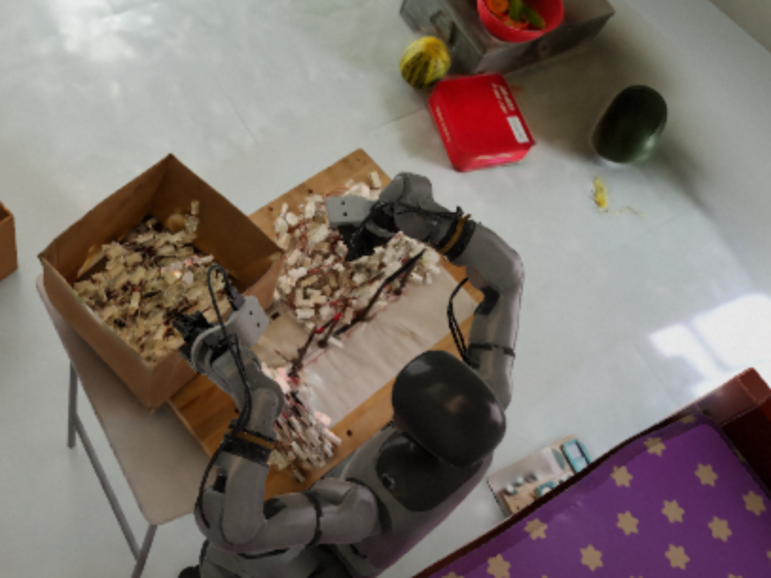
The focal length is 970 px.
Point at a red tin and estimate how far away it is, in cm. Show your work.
Location: (463, 122)
Edges: (465, 77), (496, 162)
Span in pixels = √((496 - 465)² + (162 - 77)²) = 90 px
Actual span ≈ 29.2 cm
Distance = focal length · actual span / span in pixels = 970 · 29.2 / 90 = 314.7 cm
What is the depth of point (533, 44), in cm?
308.2
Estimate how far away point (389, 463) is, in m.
1.292
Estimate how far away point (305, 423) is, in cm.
153.7
